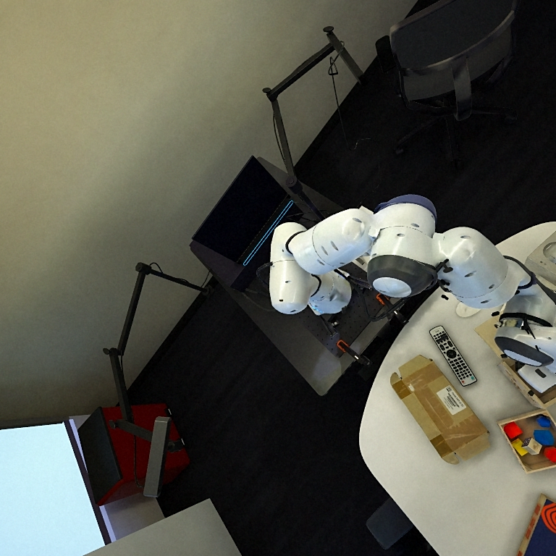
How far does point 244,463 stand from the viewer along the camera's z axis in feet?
7.019

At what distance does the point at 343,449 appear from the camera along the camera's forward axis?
1869 mm

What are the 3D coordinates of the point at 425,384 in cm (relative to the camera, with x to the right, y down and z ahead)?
(48.8, 35.1, 105.4)

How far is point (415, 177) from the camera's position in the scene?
211.7cm

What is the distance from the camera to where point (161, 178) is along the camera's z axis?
1867 millimetres

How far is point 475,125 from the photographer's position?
2.021 meters

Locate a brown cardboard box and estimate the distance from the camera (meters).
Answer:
[430, 399], 1.032 meters

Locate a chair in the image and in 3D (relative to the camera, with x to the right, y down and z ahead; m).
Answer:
(473, 36), at (0.823, -1.018, 1.342)

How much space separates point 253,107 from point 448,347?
68.99 inches

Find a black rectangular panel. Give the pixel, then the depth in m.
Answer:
(248, 191), 1.144 m

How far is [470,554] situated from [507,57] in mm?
1950

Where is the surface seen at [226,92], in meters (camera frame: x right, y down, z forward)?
(-0.297, -1.066, 1.827)

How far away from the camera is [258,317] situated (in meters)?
1.349

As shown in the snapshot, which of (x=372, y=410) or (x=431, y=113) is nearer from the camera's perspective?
(x=372, y=410)

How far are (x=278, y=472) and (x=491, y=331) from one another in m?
1.638

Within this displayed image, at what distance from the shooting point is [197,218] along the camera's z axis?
7.193ft

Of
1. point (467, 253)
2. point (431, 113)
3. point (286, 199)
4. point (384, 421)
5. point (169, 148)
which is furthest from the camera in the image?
point (169, 148)

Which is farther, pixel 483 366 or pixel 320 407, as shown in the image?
pixel 320 407

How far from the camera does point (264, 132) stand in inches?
84.77

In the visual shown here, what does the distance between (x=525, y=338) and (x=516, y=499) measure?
0.576 metres
